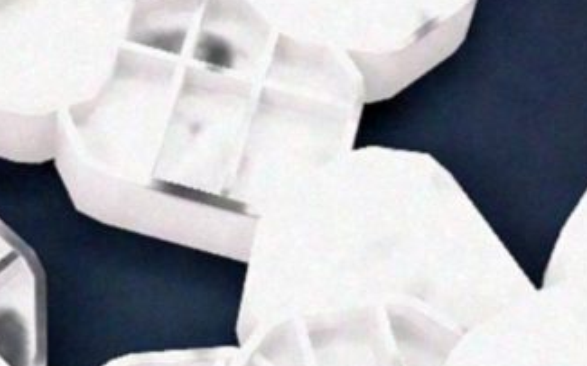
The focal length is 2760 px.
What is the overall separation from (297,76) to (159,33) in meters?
0.02

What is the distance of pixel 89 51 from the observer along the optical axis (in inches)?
16.73

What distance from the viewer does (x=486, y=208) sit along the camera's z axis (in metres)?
0.44

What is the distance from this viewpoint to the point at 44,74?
422 mm

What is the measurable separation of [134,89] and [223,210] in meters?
0.03

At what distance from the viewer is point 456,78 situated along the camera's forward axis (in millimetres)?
449

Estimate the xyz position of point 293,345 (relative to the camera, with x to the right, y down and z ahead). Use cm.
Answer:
(0.0, 2.3, 38.6)

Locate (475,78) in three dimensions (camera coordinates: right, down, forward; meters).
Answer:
(0.030, -0.017, 0.449)

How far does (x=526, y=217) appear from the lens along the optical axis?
43.8cm

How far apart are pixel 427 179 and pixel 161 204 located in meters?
0.04

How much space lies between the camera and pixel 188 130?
0.43 m

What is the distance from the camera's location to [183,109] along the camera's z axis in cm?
42.9

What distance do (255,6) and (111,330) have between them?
5.6 centimetres

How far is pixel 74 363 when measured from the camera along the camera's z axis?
0.42m

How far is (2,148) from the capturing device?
43.1 cm

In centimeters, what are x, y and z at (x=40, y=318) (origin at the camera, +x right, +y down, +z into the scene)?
(-3.7, 2.0, 40.3)
